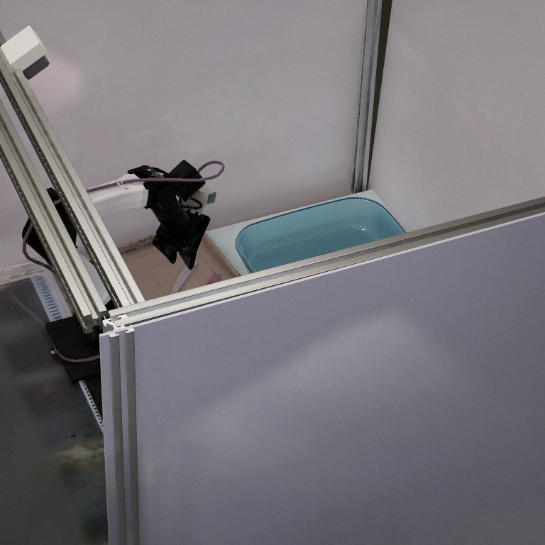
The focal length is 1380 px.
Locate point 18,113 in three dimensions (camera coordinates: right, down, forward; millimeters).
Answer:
(-367, -229, 1995)

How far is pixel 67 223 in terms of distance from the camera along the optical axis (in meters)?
2.635

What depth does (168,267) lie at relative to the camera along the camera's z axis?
10.411 ft

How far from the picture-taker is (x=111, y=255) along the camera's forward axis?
5.783 feet

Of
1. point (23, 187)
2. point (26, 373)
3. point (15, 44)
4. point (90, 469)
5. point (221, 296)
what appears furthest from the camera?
point (26, 373)

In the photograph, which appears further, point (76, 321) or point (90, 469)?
point (76, 321)

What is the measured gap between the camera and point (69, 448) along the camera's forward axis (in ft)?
9.074

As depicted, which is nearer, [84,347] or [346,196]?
[84,347]

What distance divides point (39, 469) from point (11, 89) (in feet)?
3.200

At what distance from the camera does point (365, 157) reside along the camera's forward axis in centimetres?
335.3

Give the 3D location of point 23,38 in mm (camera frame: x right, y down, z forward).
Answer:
(-371, -348, 2053)

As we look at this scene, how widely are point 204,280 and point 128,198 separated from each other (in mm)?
457

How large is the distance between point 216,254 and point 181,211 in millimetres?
334

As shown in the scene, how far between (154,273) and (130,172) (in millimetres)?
425

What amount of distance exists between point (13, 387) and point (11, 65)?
3.332 feet

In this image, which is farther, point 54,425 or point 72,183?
point 54,425

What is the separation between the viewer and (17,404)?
2846 mm

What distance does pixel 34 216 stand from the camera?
175.7 centimetres

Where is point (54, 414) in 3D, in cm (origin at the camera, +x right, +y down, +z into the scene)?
(-44.8, 29.2, 283.0)

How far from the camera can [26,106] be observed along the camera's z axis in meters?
1.978

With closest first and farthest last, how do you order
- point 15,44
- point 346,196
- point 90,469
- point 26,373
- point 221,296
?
point 221,296 → point 15,44 → point 90,469 → point 26,373 → point 346,196

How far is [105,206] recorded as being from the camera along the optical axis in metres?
2.712

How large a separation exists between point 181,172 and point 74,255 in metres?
1.161
